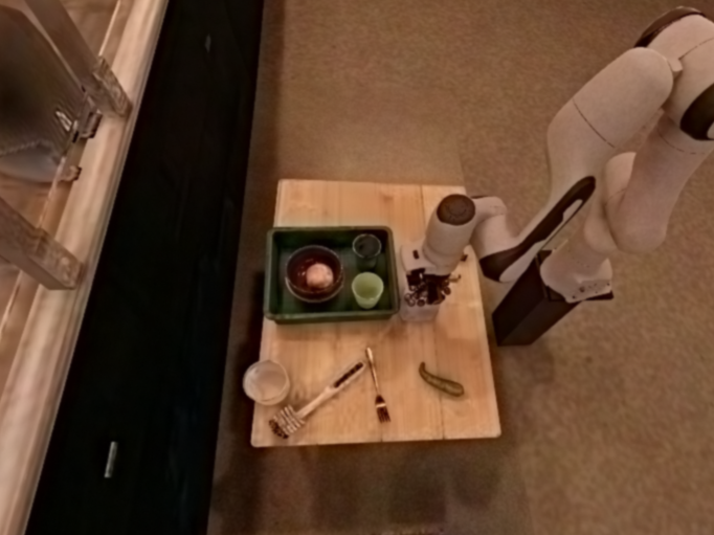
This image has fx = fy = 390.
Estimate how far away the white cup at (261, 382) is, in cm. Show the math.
Actual span ≈ 10.2 cm
Edge pixels: (243, 382), (288, 382)
Span in pixels = 288 - 243 = 45 px
Distance from the camera = focal length · actual span / span in pixels = 390 · 10.2 / 45 = 88.4 cm
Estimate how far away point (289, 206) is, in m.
1.178
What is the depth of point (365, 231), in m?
1.098
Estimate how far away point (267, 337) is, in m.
1.001
